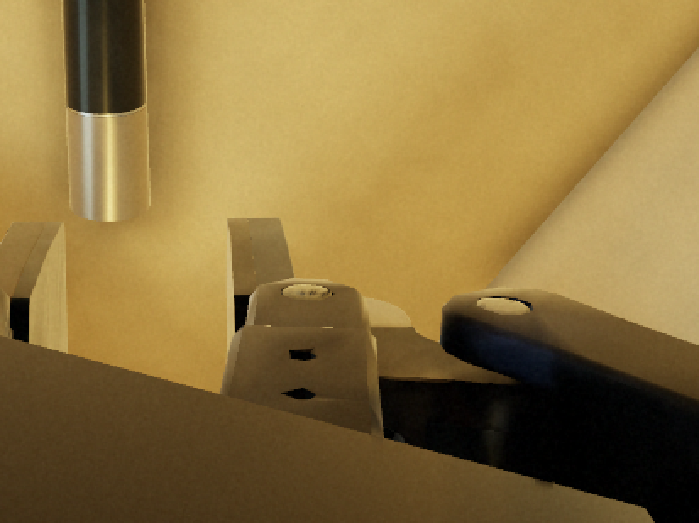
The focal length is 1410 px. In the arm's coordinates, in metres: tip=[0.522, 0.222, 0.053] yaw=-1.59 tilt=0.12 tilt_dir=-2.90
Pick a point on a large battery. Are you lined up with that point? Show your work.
Large battery: at (95, 109)
Spot straight below the gripper: (150, 130)
Offset right in the picture ≈ -0.009 m
Offset up in the picture ≈ 0.008 m
Picture right, in the arm's axes = (cos(yaw), sin(yaw)) = (cos(-1.59), sin(-1.59)) = (-0.019, -1.000)
Picture up, in the arm's axes = (-sin(yaw), cos(yaw)) = (1.000, -0.019)
Move = offset right × picture right + offset up × picture up = -0.009 × (-0.019, -1.000) + 0.008 × (1.000, -0.019) = (0.008, 0.009) m
Goal = tip + move = (0.522, 0.222) + (0.008, 0.009) = (0.530, 0.231) m
Distance to move = √(0.008² + 0.009²) = 0.012 m
Lined up (within 0.02 m)? 0.012 < 0.02, so yes
